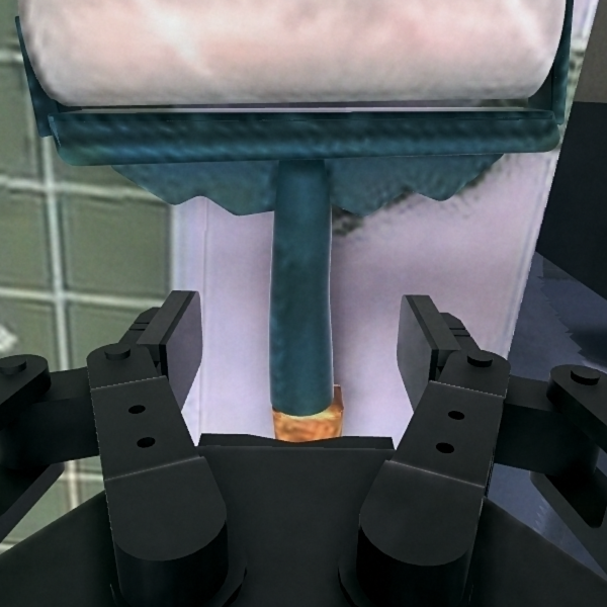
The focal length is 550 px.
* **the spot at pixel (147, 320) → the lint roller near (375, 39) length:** 104mm
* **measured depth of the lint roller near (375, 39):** 163mm
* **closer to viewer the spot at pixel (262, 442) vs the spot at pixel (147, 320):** The spot at pixel (262, 442)
